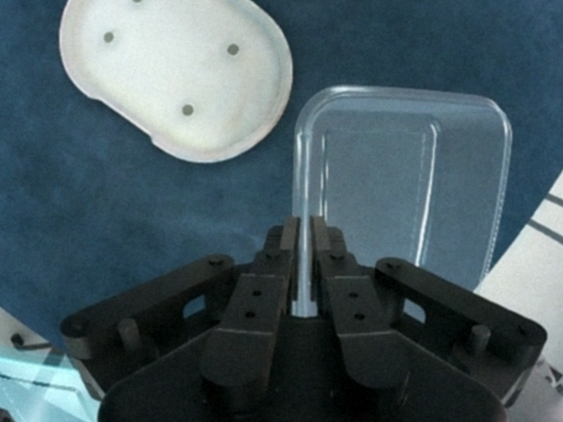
Along the viewing direction, how far away is the white oval tray at pixel [226, 95], in cm? Round it. around 22 cm
Along the viewing direction, how far away is pixel [153, 21], in cm? Round it. around 20 cm
Along the viewing direction, how far away is pixel [536, 357], in cm? Round it. around 7 cm
Along the viewing direction, how far away is pixel [317, 263], in cm? Round it. around 12 cm
Along the viewing direction, how far away is pixel [507, 20], in cm? Round it. around 22 cm
Along the viewing direction, how far away is pixel [546, 3], in cm? Round it. around 21 cm
Pixel [513, 330] is how far from the camera, in cm? Round it. around 7 cm
